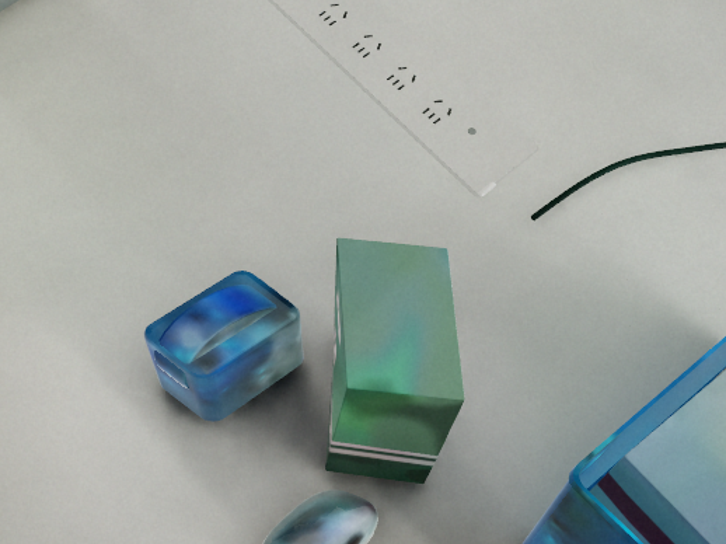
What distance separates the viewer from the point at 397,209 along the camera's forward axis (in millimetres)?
903

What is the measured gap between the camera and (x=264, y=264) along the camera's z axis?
2.857 ft

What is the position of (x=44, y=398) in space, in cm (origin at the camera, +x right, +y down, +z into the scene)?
(-21.8, 8.7, 80.8)

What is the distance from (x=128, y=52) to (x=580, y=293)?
40.6cm

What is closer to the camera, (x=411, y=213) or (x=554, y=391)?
(x=554, y=391)

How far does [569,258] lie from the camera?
35.41 inches

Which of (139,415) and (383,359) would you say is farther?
(139,415)

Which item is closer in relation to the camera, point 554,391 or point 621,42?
point 554,391

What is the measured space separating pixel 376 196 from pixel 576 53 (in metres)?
0.228

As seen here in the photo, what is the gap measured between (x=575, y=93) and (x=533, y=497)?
1.146ft

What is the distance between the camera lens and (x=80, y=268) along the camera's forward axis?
2.802 ft

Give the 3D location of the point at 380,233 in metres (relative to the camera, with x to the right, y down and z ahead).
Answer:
(0.013, -0.029, 0.892)

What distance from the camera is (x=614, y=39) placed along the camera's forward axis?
3.283 ft

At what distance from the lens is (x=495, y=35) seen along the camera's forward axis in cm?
98.9

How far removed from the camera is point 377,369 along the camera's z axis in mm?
679

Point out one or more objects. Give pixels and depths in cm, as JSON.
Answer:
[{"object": "green carton", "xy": [418, 400], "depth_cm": 67.6}]

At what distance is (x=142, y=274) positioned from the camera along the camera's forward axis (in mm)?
857

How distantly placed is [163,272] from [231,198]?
80mm
